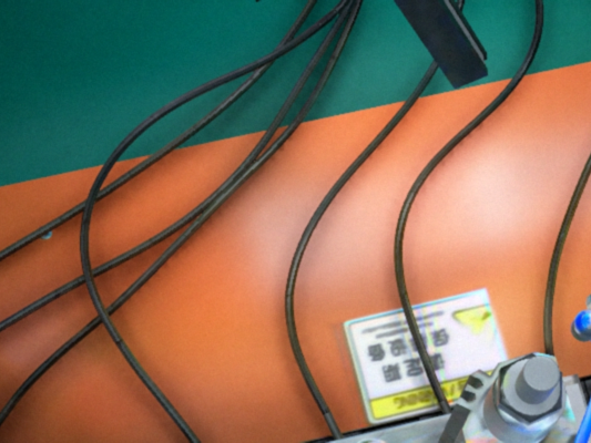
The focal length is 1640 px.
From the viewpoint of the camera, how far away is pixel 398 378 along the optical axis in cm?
73.2

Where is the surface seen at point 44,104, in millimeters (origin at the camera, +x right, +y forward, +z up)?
(-121, 793, 57)

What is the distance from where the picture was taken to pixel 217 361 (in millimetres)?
733

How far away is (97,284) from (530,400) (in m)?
0.273

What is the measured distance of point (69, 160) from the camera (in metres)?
0.784

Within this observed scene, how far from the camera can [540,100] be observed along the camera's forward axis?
780 millimetres

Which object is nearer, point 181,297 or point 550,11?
point 181,297

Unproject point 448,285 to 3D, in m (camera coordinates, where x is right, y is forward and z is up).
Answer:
(0.070, 0.747, -0.029)

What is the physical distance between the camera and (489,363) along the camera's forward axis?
73.4 centimetres

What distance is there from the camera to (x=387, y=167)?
767mm

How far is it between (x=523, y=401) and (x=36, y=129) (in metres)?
0.339

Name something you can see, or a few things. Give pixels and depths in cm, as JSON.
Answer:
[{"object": "black cable", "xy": [236, 185], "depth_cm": 75.4}]

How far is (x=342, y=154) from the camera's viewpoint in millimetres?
769

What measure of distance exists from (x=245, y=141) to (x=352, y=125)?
5.1 centimetres

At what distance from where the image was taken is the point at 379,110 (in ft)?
2.550

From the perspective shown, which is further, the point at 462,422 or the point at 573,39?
the point at 573,39

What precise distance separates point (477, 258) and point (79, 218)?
184 mm

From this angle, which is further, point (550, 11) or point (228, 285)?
point (550, 11)
